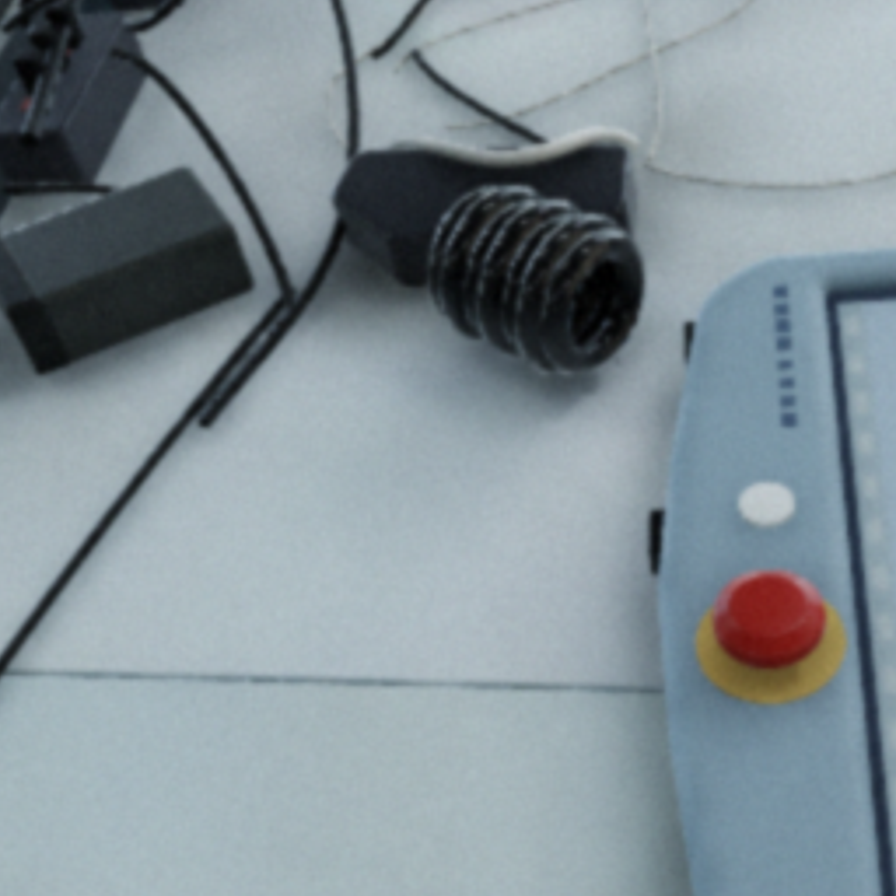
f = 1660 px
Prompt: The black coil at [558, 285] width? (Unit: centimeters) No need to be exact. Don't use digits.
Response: Eight centimetres

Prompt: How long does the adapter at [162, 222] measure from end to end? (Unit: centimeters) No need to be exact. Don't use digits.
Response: Nine centimetres

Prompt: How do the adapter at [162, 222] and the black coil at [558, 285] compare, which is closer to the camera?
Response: The black coil

